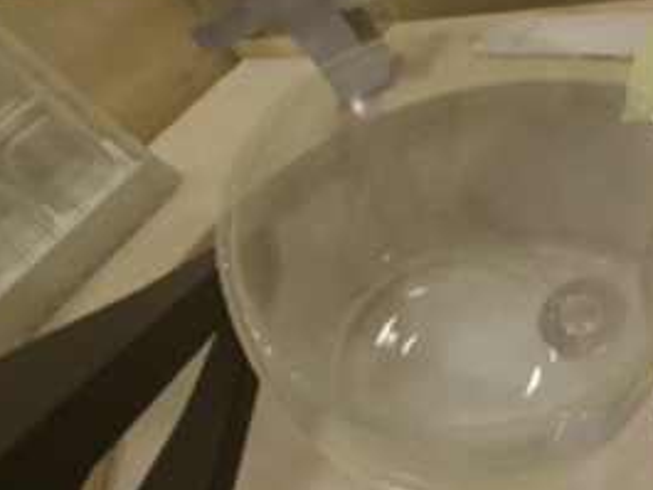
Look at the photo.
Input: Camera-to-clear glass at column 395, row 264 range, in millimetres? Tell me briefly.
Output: Somewhere near 148 millimeters.
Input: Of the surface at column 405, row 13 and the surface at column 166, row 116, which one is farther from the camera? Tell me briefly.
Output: I'd go with the surface at column 166, row 116.
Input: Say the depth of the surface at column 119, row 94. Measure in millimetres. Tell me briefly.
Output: The depth is 712 millimeters.
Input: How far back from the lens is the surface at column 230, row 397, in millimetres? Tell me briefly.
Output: Estimated at 108 millimeters.
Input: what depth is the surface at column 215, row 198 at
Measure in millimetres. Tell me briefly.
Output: That's 529 millimeters.
